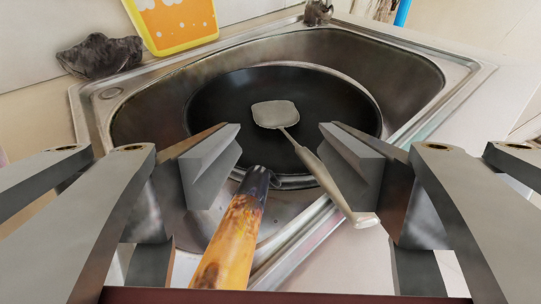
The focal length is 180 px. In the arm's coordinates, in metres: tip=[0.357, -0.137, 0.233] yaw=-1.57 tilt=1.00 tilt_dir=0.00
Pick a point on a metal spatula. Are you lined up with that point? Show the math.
Metal spatula: pixel (271, 116)
Spot straight below the gripper: (278, 234)
Error right in the picture ≈ -0.017 m
Error up in the picture ≈ 0.229 m
Picture right, in the arm's axes = (cos(yaw), sin(yaw)) = (cos(-1.57), sin(-1.57)) = (0.001, -1.000)
Picture up, in the arm's axes = (-sin(yaw), cos(yaw)) = (1.000, 0.001)
Move = error right * picture right + error up * picture up = -0.017 * (0.001, -1.000) + 0.229 * (1.000, 0.001) = (0.229, 0.017) m
Target = tip + move = (0.357, -0.137) + (0.229, 0.017) = (0.586, -0.120) m
Distance to move = sqrt(0.229^2 + 0.017^2) = 0.230 m
Lined up (within 0.02 m)? 0.230 >= 0.02, so no
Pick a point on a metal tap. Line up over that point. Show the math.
Metal tap: pixel (315, 8)
Spot straight below the gripper: (278, 234)
Error right in the picture ≈ 0.080 m
Error up in the picture ≈ 0.432 m
Picture right, in the arm's axes = (cos(yaw), sin(yaw)) = (cos(-1.57), sin(-1.57)) = (0.001, -1.000)
Picture up, in the arm's axes = (-sin(yaw), cos(yaw)) = (1.000, 0.001)
Move = error right * picture right + error up * picture up = 0.080 * (0.001, -1.000) + 0.432 * (1.000, 0.001) = (0.432, -0.080) m
Target = tip + move = (0.357, -0.137) + (0.432, -0.080) = (0.789, -0.217) m
Distance to move = sqrt(0.432^2 + (-0.080)^2) = 0.439 m
Lined up before moving (within 0.02 m)? 0.439 >= 0.02, so no
